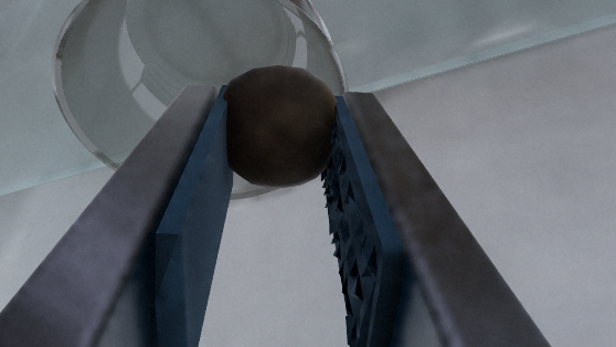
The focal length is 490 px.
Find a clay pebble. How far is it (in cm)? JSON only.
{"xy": [261, 151], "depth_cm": 8.1}
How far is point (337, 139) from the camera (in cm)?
7.6
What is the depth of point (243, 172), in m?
0.085
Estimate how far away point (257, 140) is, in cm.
8.0
